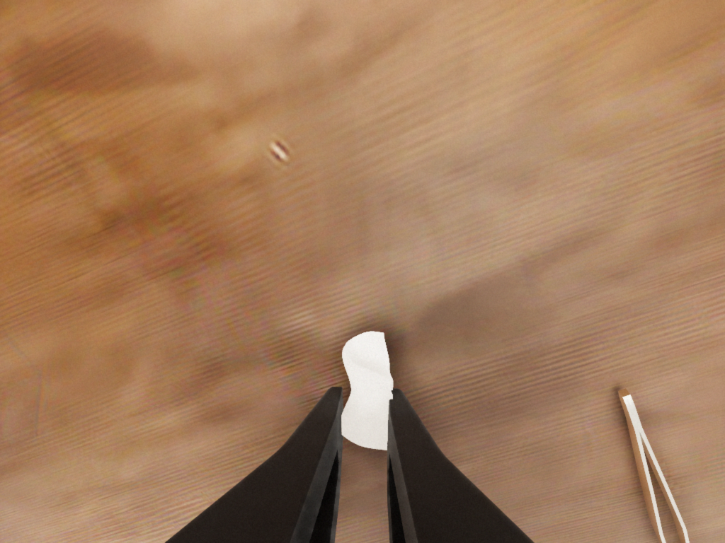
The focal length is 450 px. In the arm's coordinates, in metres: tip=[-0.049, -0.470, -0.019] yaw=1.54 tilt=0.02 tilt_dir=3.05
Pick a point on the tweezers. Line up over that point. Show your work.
Tweezers: pixel (637, 438)
Going straight down, the gripper lands at: (366, 375)
Gap right in the picture ≈ 0.073 m
Gap up in the picture ≈ -0.013 m
Picture right, in the arm's axes = (cos(yaw), sin(yaw)) = (cos(1.54), sin(1.54)) = (0.031, 1.000)
Picture up, in the arm's axes = (-sin(yaw), cos(yaw)) = (-1.000, 0.031)
Move = gap right × picture right + gap up × picture up = 0.073 × (0.031, 1.000) + (-0.013) × (-1.000, 0.031) = (0.015, 0.073) m
Goal = tip + move = (-0.049, -0.470) + (0.015, 0.073) = (-0.034, -0.397) m
Length of the move = √(0.015² + 0.073²) = 0.075 m
Lined up to begin with (within 0.02 m)? 0.075 ≥ 0.02, so no
